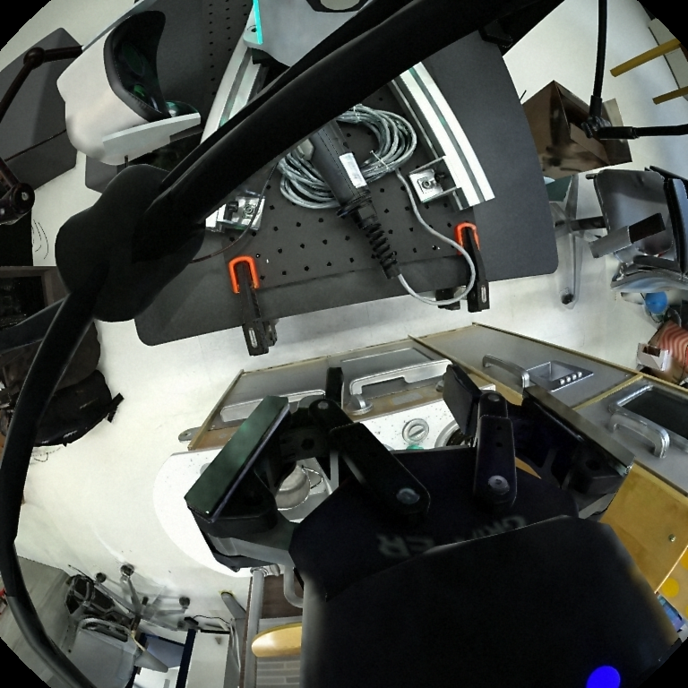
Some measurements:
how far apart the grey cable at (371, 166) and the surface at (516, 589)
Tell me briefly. ~35.0 cm
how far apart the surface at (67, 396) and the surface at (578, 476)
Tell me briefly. ~132.2 cm
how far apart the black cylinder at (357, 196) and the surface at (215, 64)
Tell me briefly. ~28.2 cm
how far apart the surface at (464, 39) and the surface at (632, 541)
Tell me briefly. ~75.3 cm
